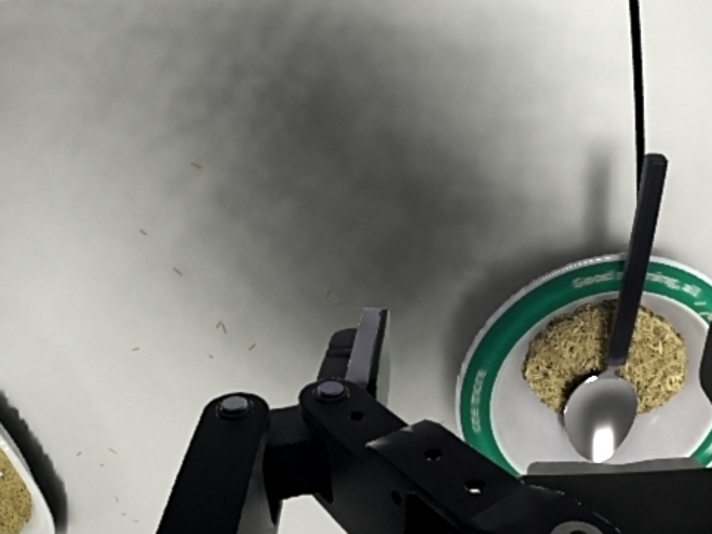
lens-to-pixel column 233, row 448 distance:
3.8 inches
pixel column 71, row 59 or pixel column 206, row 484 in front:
Pixel column 206, row 484
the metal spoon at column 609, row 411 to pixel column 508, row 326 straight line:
3.9 inches
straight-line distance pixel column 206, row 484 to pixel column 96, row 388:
13.7 inches
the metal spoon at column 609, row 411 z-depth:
12.7 inches
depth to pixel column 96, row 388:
15.5 inches
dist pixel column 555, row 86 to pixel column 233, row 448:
10.0 inches
